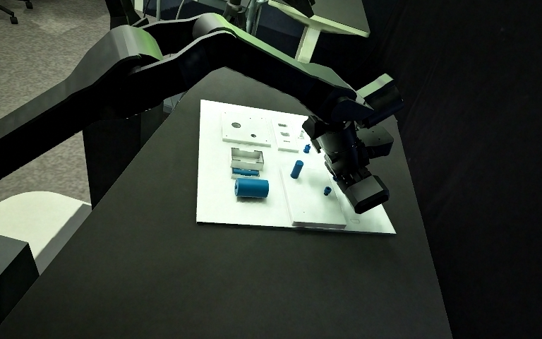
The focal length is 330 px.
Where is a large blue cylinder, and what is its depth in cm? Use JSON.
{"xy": [245, 186], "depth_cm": 59.5}
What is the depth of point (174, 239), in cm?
51.8
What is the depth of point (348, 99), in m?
0.431
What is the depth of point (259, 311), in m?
0.467
